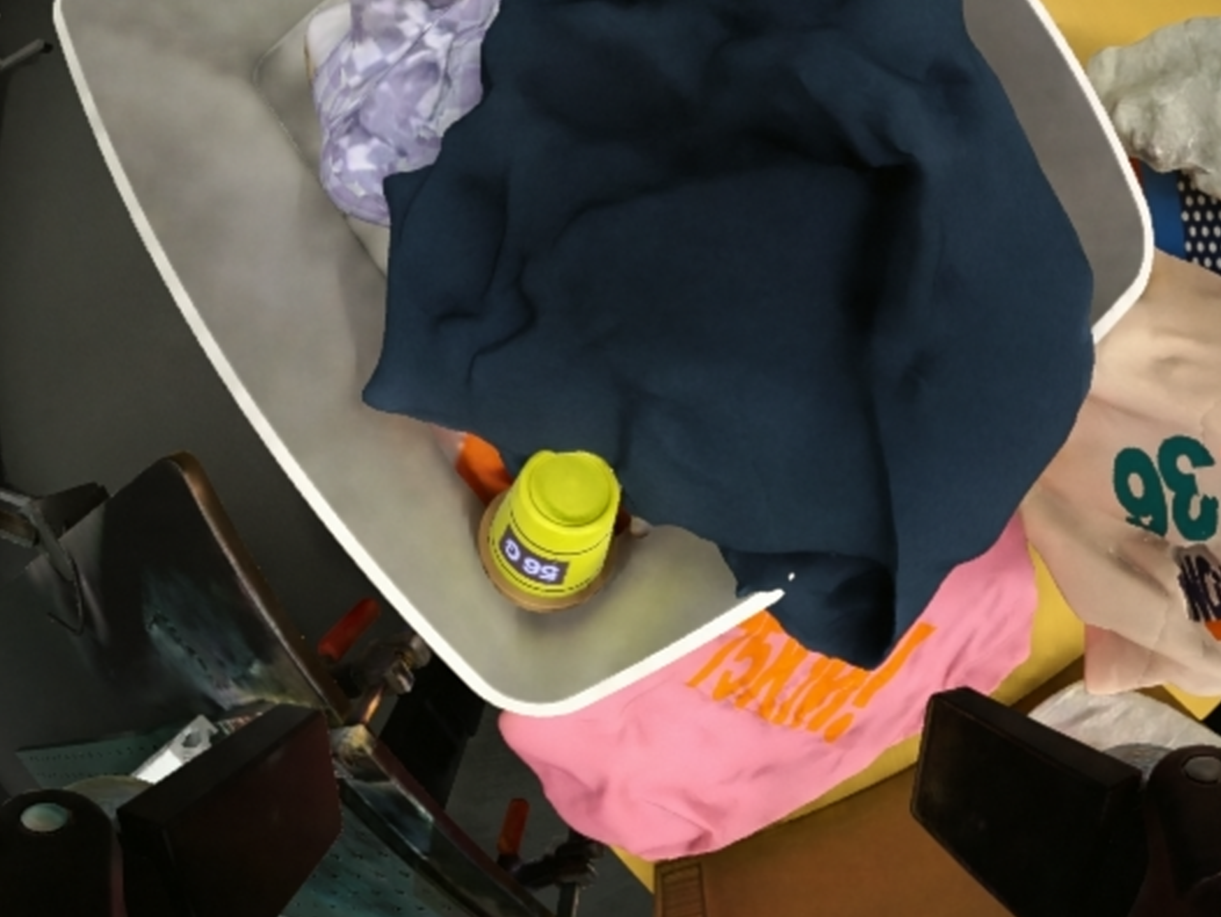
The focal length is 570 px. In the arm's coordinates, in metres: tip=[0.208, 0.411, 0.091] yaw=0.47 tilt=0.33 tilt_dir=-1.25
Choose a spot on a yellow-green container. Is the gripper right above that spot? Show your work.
Yellow-green container: pixel (544, 549)
Going straight down, the gripper lands at: (627, 492)
Error right in the picture ≈ -0.026 m
Error up in the picture ≈ -0.015 m
Picture right, in the arm's axes = (cos(yaw), sin(yaw)) = (cos(0.47), sin(0.47)) = (0.892, 0.453)
Picture up, in the arm's axes = (-sin(yaw), cos(yaw)) = (-0.453, 0.892)
Move = error right · picture right + error up · picture up = -0.026 · (0.892, 0.453) + (-0.015) · (-0.453, 0.892) = (-0.016, -0.025) m
Target = tip + move = (0.208, 0.411) + (-0.016, -0.025) = (0.192, 0.386) m
Length of the move = √((-0.016)² + (-0.025)²) = 0.030 m
Lined up (within 0.02 m)? 0.030 ≥ 0.02, so no
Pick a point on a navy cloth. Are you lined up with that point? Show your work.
Navy cloth: pixel (723, 226)
Going straight down, the gripper lands at: (627, 492)
Error right in the picture ≈ 0.022 m
Error up in the picture ≈ 0.084 m
Picture right, in the arm's axes = (cos(yaw), sin(yaw)) = (cos(0.47), sin(0.47)) = (0.892, 0.453)
Picture up, in the arm's axes = (-sin(yaw), cos(yaw)) = (-0.453, 0.892)
Move = error right · picture right + error up · picture up = 0.022 · (0.892, 0.453) + 0.084 · (-0.453, 0.892) = (-0.018, 0.085) m
Target = tip + move = (0.208, 0.411) + (-0.018, 0.085) = (0.190, 0.496) m
Length of the move = √((-0.018)² + 0.085²) = 0.087 m
Lined up (within 0.02 m)? 0.087 ≥ 0.02, so no
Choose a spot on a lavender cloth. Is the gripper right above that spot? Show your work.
Lavender cloth: pixel (395, 31)
Going straight down, the gripper lands at: (627, 492)
Error right in the picture ≈ -0.093 m
Error up in the picture ≈ 0.179 m
Picture right, in the arm's axes = (cos(yaw), sin(yaw)) = (cos(0.47), sin(0.47)) = (0.892, 0.453)
Picture up, in the arm's axes = (-sin(yaw), cos(yaw)) = (-0.453, 0.892)
Move = error right · picture right + error up · picture up = -0.093 · (0.892, 0.453) + 0.179 · (-0.453, 0.892) = (-0.164, 0.118) m
Target = tip + move = (0.208, 0.411) + (-0.164, 0.118) = (0.044, 0.529) m
Length of the move = √((-0.164)² + 0.118²) = 0.202 m
Lined up (within 0.02 m)? 0.202 ≥ 0.02, so no
